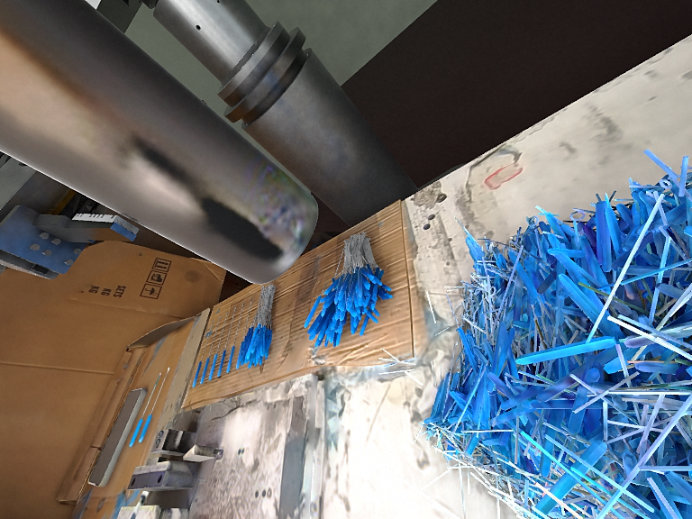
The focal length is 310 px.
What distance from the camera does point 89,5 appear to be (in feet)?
0.417

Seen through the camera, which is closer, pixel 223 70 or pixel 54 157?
pixel 54 157

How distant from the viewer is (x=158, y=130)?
133 millimetres

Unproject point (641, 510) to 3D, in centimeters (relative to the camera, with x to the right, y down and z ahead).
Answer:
(10.8, 9.2, 11.2)

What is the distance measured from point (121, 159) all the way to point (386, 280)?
290mm

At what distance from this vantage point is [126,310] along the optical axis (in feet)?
2.756

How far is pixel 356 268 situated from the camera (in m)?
0.357

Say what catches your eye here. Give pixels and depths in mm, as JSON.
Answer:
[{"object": "dark grey metal block", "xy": [165, 441], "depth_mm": 412}, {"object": "grey phone", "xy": [127, 414], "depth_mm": 617}]

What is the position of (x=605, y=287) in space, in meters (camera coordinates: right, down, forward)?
(0.125, 0.014, 0.148)

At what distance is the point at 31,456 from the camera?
0.608 metres

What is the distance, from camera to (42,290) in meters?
0.777

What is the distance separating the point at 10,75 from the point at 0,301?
0.952m

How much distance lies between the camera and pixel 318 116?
0.447 meters

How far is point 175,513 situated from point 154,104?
1.486 ft

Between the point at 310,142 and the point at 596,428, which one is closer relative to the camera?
the point at 596,428

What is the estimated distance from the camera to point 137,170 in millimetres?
134

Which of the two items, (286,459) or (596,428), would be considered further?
(286,459)

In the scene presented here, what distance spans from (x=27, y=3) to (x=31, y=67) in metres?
0.021
